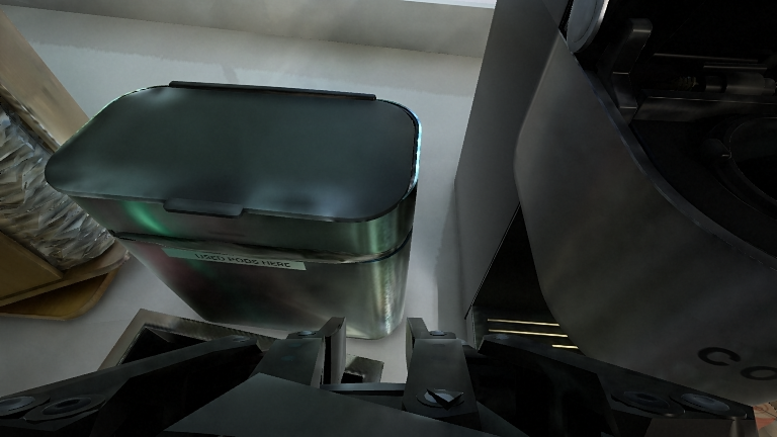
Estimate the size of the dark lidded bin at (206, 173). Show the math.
True span ~ 22.4 cm
Edge pixels: (47, 182), (413, 221)
Span in pixels = sqrt((413 - 47)**2 + (221 - 182)**2) = 368 px
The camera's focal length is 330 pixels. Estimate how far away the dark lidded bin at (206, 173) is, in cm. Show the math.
Depth = focal length * true span / span in pixels = 330 * 22.4 / 368 = 20.1 cm
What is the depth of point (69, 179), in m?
0.20
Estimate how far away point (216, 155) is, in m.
0.22
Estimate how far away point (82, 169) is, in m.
0.21
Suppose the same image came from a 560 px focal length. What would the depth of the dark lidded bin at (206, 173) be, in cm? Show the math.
Depth = focal length * true span / span in pixels = 560 * 22.4 / 368 = 34.1 cm
